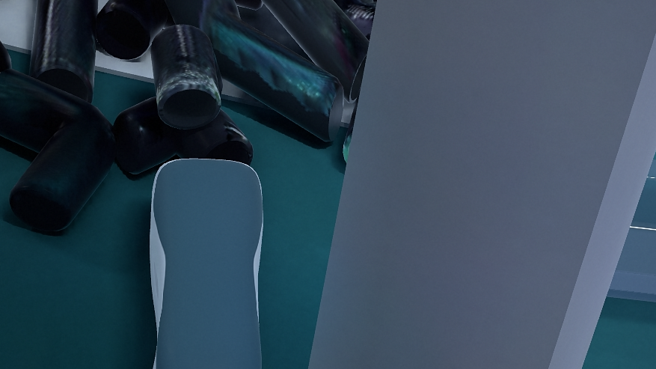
1. In this picture, how far from the camera is the spot at (132, 316) (cm)? Answer in JSON.
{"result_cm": 62.5}
2. Work out how far the spot at (299, 32) is from the camera's viewpoint. Use cm. Answer in JSON.
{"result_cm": 70.5}
3. Judging from the image, how far is the spot at (220, 203) from the spot at (132, 316) (cm)? Answer in JSON.
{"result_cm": 5.0}
4. Find the distance between the spot at (342, 120) and the camera. Use cm. Answer in JSON.
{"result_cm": 70.5}
5. Depth of the spot at (291, 197) from the viewer (cm)? Answer in JSON.
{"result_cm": 67.5}
